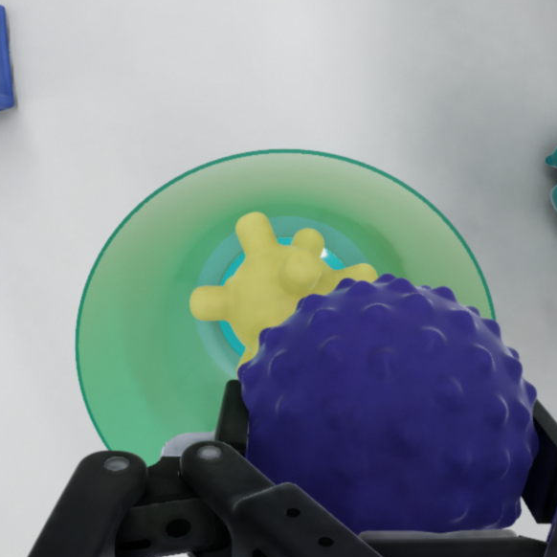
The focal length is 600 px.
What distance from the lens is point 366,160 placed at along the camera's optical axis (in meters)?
0.272

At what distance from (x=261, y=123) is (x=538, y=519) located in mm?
203

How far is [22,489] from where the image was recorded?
31.7 cm

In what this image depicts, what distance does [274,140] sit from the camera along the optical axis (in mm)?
271

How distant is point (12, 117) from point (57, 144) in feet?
0.094

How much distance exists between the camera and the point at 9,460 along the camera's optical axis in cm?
31.2

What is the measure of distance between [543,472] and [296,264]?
0.373 feet

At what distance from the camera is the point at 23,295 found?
29.0 cm

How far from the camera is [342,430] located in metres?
0.121

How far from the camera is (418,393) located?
0.121 m

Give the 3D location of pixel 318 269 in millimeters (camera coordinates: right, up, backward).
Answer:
(14, 3, -217)

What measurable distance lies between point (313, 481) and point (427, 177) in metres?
0.187

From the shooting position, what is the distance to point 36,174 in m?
0.276

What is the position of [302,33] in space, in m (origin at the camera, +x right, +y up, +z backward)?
(0.011, 0.112, -0.260)

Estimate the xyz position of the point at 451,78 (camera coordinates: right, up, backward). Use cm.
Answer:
(7.9, 9.4, -26.2)

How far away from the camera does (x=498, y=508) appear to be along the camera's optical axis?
0.122 metres
